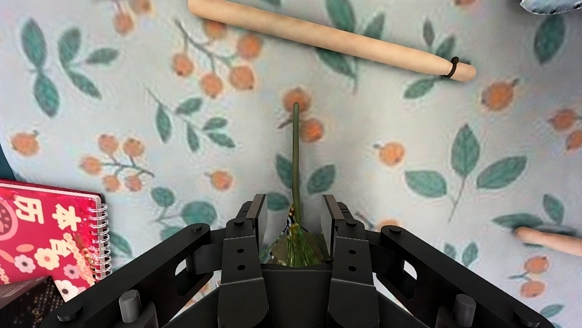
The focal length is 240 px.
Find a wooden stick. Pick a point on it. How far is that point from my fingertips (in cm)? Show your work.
Where the fingertips would meet: pixel (294, 211), depth ≈ 15.4 cm
Wooden stick: pixel (298, 31), depth ≈ 18.6 cm
Ahead = object depth − fingertip depth = 18.6 − 15.4 = 3.2 cm
Right of the fingertips ≈ 0.3 cm
Down from the fingertips ≈ -13.3 cm
Distance = √(ahead² + right² + down²) = √(3.2² + 0.3² + (-13.3)²) = 13.7 cm
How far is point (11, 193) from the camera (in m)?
0.231
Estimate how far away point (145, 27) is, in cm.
20.3
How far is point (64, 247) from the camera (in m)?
0.244
